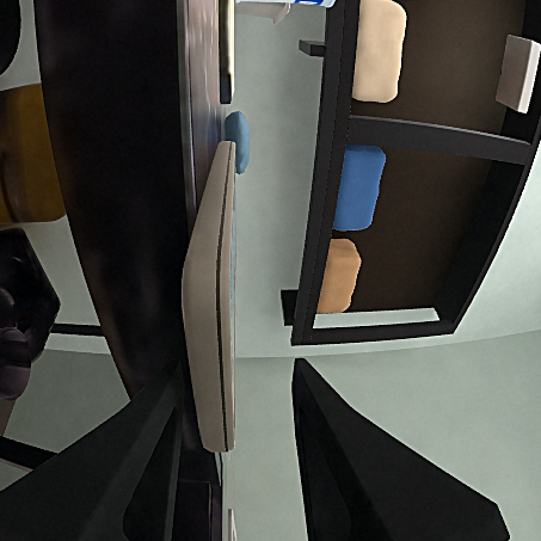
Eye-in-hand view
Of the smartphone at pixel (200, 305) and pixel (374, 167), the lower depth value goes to the smartphone at pixel (200, 305).
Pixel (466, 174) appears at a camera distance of 763 millimetres.
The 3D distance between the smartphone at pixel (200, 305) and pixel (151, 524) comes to 63 millimetres.
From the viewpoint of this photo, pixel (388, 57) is 502 millimetres away.
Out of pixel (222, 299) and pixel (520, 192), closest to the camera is pixel (222, 299).
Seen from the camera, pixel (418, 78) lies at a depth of 608 millimetres.
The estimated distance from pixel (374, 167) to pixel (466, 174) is 315 millimetres.
